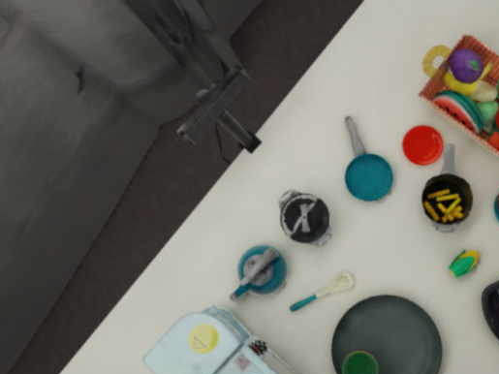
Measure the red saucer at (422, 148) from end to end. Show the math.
True size ~ 9.7 cm
Opposite edges: (408, 130), (436, 159)
Apparent size = sqrt((436 - 408)**2 + (159 - 130)**2) = 40 px
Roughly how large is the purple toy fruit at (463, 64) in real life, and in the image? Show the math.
True size ~ 7.8 cm
Opposite edges: (450, 58), (481, 73)
Apparent size = sqrt((481 - 450)**2 + (73 - 58)**2) = 34 px
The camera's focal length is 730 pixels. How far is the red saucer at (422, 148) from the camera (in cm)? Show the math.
Distance from the camera = focal length * true size / apparent size = 730 * 9.7 / 40 = 177.0 cm
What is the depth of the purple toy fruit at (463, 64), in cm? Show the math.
Distance from the camera = focal length * true size / apparent size = 730 * 7.8 / 34 = 167.5 cm
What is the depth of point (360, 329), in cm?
169.8
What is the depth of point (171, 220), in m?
2.567
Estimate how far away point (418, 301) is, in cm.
170.0
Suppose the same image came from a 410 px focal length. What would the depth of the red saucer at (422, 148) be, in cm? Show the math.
Distance from the camera = focal length * true size / apparent size = 410 * 9.7 / 40 = 99.4 cm
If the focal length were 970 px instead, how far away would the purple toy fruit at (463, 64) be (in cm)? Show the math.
Distance from the camera = focal length * true size / apparent size = 970 * 7.8 / 34 = 222.5 cm
